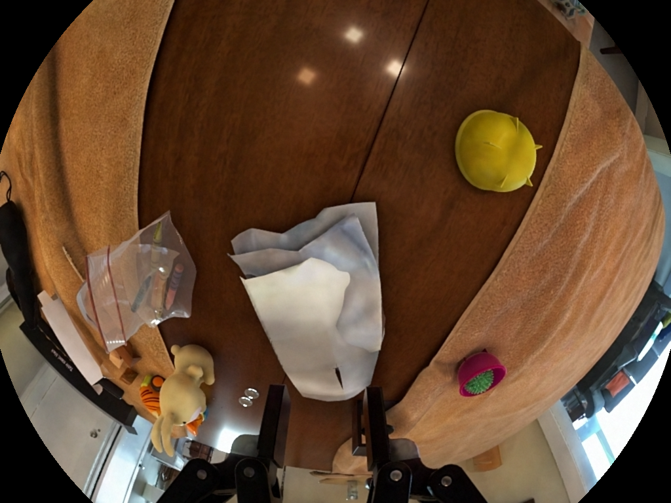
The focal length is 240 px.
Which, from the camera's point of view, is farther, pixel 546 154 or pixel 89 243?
pixel 89 243

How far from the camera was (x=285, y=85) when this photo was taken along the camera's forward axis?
0.125 metres

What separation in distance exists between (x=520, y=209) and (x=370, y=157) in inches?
5.33

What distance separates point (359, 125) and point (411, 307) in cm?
15.3

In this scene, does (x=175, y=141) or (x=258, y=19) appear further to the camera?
(x=175, y=141)

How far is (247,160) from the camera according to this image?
0.147m

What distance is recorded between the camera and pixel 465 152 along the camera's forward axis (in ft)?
0.429

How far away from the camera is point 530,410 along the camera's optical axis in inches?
14.55

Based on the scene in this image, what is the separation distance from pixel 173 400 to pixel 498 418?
584 mm

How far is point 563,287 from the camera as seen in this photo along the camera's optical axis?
184mm

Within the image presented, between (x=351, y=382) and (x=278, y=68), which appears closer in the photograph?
(x=278, y=68)

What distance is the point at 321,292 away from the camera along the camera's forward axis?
17.0cm

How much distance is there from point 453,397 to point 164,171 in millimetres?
422

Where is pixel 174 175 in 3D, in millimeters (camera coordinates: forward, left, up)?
(149, 123, 58)

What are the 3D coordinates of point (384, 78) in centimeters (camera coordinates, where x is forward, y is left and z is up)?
(12.2, -3.1, 10.9)

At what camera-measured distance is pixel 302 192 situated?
15.7 centimetres

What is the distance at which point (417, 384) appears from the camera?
24.4 centimetres
